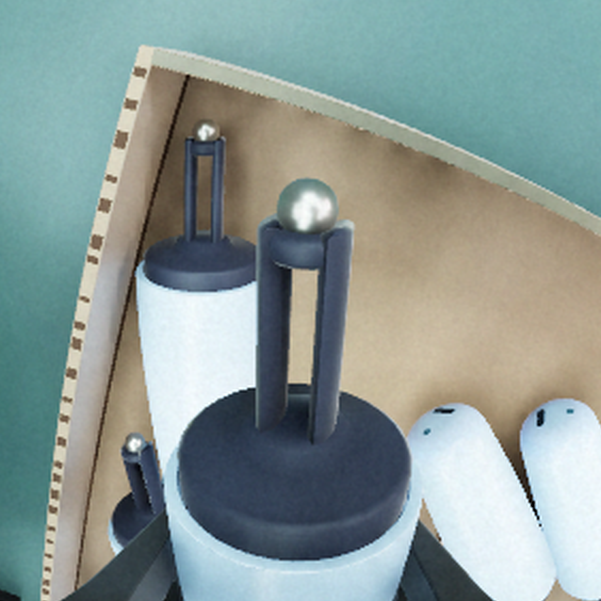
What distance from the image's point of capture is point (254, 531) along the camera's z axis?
69 mm

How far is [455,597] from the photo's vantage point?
68mm

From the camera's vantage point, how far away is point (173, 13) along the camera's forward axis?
0.166 metres

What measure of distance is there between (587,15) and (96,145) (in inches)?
6.52

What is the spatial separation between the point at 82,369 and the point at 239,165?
7.9 centimetres

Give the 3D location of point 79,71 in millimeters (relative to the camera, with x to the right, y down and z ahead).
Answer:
(-70, -76, 172)

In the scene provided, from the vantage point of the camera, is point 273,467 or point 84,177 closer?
point 273,467

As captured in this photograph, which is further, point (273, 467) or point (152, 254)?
point (152, 254)

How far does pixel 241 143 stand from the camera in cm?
17.9

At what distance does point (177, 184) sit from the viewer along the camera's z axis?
0.183 m

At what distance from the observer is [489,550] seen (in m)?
0.192

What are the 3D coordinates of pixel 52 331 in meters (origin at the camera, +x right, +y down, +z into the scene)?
(-0.094, 0.010, 0.208)

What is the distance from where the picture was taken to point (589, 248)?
0.619ft

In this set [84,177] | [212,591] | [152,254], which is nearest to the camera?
[212,591]

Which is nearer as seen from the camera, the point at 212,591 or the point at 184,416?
the point at 212,591

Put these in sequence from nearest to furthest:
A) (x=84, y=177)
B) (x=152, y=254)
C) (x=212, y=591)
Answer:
(x=212, y=591)
(x=152, y=254)
(x=84, y=177)

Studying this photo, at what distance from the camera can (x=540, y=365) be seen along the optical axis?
0.679 feet

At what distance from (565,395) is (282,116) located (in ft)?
0.485

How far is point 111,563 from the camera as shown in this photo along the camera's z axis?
76 millimetres

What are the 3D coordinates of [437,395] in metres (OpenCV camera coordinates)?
(0.052, 0.035, 0.212)

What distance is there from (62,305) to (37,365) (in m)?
0.030

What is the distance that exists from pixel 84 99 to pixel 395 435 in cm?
15.1

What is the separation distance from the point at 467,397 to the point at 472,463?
0.033m
